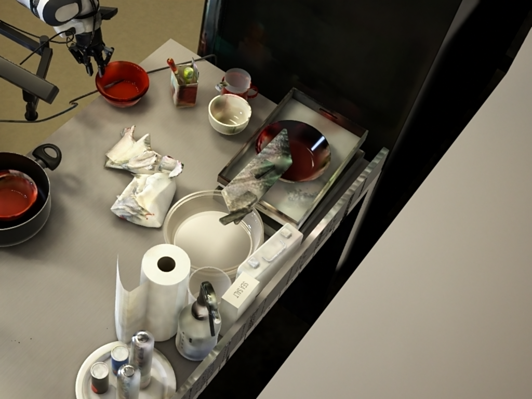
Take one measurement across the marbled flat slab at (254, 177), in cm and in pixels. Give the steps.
Real size ≈ 9.4 cm
Edge pixels: (244, 167), (268, 190)
Apparent size = sqrt((268 - 244)^2 + (190 - 167)^2) = 33 px
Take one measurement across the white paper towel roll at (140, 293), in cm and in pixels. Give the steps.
Real size ≈ 15.8 cm
Edge pixels: (115, 292), (185, 295)
Apparent size = sqrt((185 - 115)^2 + (295 - 292)^2) = 70 px
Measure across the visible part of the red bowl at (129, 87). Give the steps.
Real size ≈ 15.7 cm
Edge pixels: (95, 80), (149, 80)
Apparent size = 149 - 95 = 54 px
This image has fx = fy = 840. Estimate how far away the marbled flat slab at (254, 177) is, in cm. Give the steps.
Depth = focal length * real size / apparent size = 840 * 9.4 / 33 = 239.3 cm
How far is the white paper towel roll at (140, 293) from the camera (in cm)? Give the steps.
Depth = focal length * real size / apparent size = 840 * 15.8 / 70 = 189.6 cm
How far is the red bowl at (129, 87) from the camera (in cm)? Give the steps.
Depth = focal length * real size / apparent size = 840 * 15.7 / 54 = 244.2 cm
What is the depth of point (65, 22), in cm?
221.8
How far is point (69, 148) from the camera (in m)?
2.37
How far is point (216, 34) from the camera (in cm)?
266.5
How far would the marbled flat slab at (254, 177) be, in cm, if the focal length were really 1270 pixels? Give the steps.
Depth = focal length * real size / apparent size = 1270 * 9.4 / 33 = 361.8 cm
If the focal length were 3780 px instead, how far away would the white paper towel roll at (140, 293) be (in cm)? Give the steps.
Depth = focal length * real size / apparent size = 3780 * 15.8 / 70 = 853.2 cm
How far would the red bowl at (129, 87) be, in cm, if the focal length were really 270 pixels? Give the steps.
Depth = focal length * real size / apparent size = 270 * 15.7 / 54 = 78.5 cm
